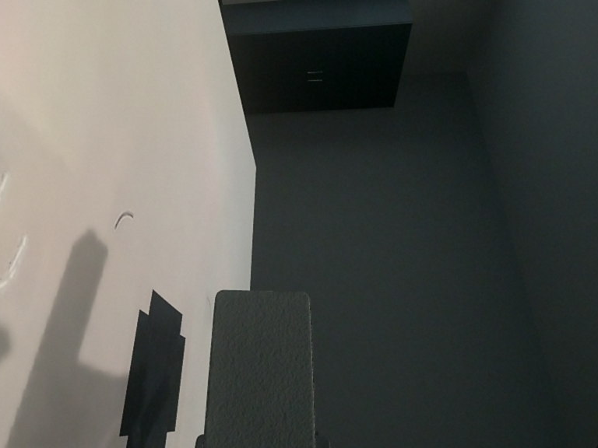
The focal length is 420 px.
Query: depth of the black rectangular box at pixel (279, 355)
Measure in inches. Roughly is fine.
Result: Somewhere near 8 in.
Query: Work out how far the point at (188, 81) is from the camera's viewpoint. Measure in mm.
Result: Roughly 533 mm from the viewpoint.
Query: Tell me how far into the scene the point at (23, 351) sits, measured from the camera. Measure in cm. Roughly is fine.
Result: 21 cm, roughly.
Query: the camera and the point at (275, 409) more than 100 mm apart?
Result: yes
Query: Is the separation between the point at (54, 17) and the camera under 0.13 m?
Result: no
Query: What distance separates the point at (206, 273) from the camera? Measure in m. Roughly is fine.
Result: Depth: 0.61 m.
